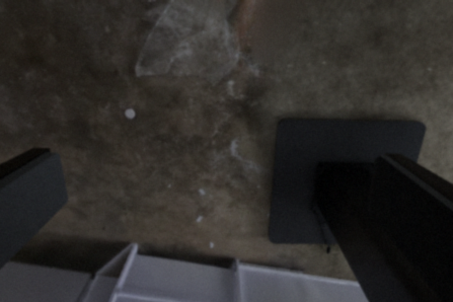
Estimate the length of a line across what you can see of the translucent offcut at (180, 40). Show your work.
Actual size ≈ 26.2 cm
Edges: (146, 40), (233, 40)
Apparent size = 233 − 146 = 87 px
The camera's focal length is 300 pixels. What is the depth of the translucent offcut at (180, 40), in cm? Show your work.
Depth = focal length × actual size / apparent size = 300 × 26.2 / 87 = 90.3 cm
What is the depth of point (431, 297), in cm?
51.5
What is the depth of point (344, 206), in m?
0.83
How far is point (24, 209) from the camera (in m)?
0.06
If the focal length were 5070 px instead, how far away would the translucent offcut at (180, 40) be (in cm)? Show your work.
Depth = focal length × actual size / apparent size = 5070 × 26.2 / 87 = 1526.8 cm
